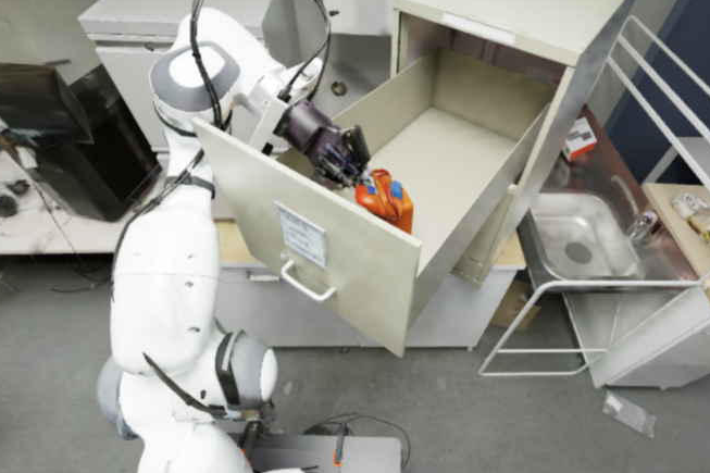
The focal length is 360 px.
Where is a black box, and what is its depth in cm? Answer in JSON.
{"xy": [42, 99], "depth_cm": 110.7}
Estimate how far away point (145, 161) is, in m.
1.593
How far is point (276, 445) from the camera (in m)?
1.028
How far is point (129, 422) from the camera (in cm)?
44.6
